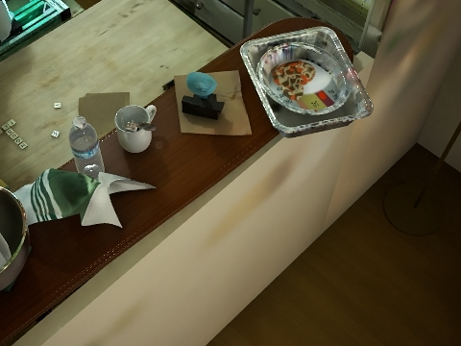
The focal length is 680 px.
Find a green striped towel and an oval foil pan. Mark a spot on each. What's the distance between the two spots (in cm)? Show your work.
Green striped towel: at (54, 190), depth ≈ 151.6 cm
Oval foil pan: at (342, 97), depth ≈ 167.3 cm
Difference in the image plane ≈ 71.3 cm
Depth difference = 167.3 - 151.6 = 15.7 cm
Total distance = √(difference in the image plane² + depth difference²) = √(71.3² + 15.7²) = 73.0 cm
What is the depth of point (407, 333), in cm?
252.0
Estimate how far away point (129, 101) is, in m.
1.966
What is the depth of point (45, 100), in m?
1.984
